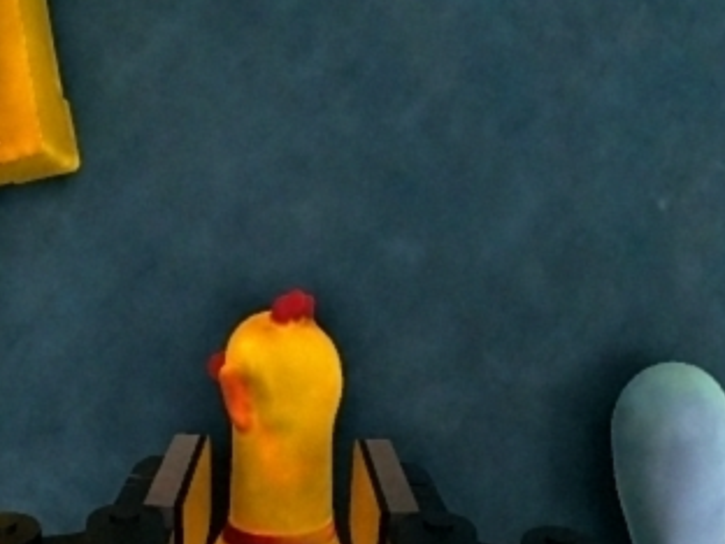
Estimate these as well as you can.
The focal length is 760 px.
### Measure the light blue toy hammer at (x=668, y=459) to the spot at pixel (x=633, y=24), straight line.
Close to 0.101 m.

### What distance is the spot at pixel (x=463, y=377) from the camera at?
Looks like 0.178 m.

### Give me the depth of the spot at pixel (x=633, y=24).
Approximately 0.170 m.

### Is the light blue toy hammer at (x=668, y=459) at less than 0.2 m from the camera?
yep

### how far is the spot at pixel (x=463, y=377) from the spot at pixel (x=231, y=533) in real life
Best guess: 0.065 m.

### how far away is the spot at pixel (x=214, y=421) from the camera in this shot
Roughly 0.173 m from the viewpoint.

